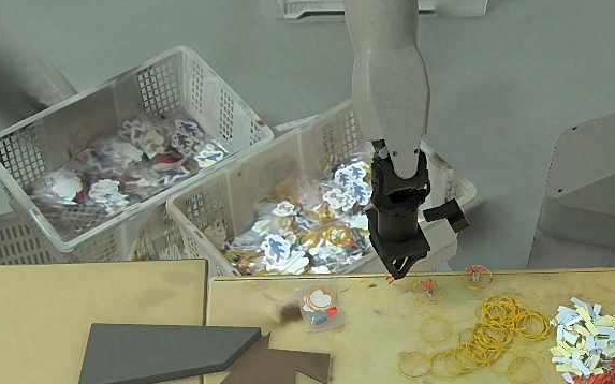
Operator: What depth does the camera see the white basket at (307, 145) at? Round it.
Robot: ~2.8 metres
Operator: What's the distance to pixel (438, 252) from the camera position? Round it.
Robot: ~2.7 metres
Operator: What depth would a depth sensor at the camera report for pixel (296, 146)? Round it.
Robot: ~2.7 metres
